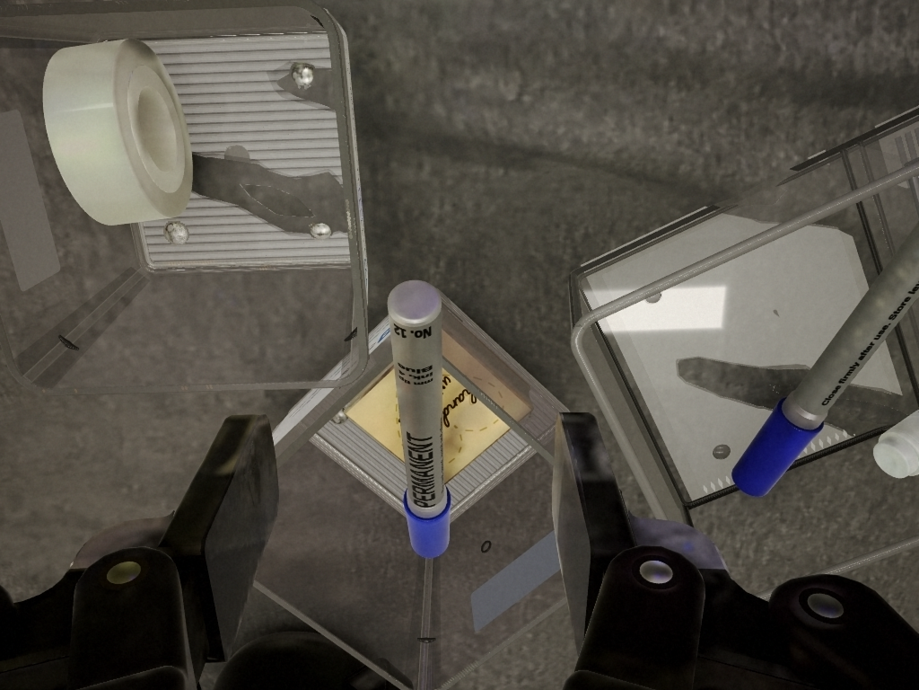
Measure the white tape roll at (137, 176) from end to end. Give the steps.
Physical size ≈ 5.0 cm
Edge pixels: (104, 42), (131, 222)
Apparent size = √((131 − 104)² + (222 − 42)²) = 182 px
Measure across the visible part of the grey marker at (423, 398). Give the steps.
Physical size ≈ 1.2 cm
Edge pixels: (397, 399), (442, 398)
Apparent size = √((442 − 397)² + (399 − 398)²) = 45 px
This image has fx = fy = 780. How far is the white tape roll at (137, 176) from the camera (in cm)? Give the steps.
Distance from the camera = focal length × physical size ÷ apparent size = 780 × 5.0 ÷ 182 = 21.4 cm
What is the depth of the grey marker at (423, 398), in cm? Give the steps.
Distance from the camera = focal length × physical size ÷ apparent size = 780 × 1.2 ÷ 45 = 20.8 cm
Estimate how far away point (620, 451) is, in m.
0.318
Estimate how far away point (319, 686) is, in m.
0.323
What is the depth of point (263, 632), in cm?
36.1
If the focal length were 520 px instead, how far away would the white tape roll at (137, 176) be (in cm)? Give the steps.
Distance from the camera = focal length × physical size ÷ apparent size = 520 × 5.0 ÷ 182 = 14.3 cm
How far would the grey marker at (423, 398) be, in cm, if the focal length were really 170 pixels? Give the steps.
Distance from the camera = focal length × physical size ÷ apparent size = 170 × 1.2 ÷ 45 = 4.5 cm
